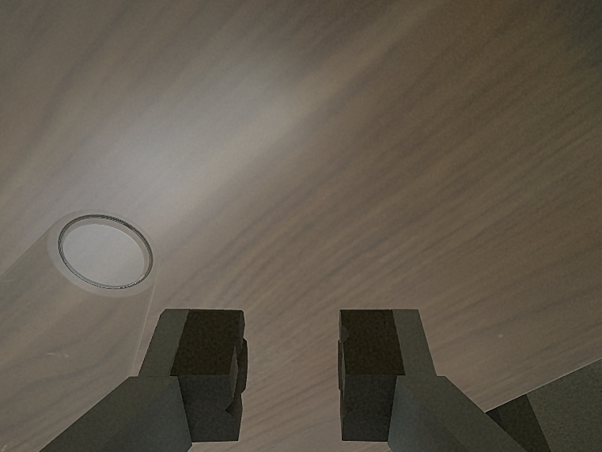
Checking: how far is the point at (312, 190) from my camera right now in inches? That's 8.4 inches.
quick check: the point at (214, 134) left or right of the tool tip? The answer is left.
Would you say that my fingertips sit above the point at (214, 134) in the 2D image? No.
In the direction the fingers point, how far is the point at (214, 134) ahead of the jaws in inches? 4.6 inches along the approach axis.
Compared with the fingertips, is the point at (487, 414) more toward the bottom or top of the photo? The point at (487, 414) is closer to the bottom edge than the fingertips.
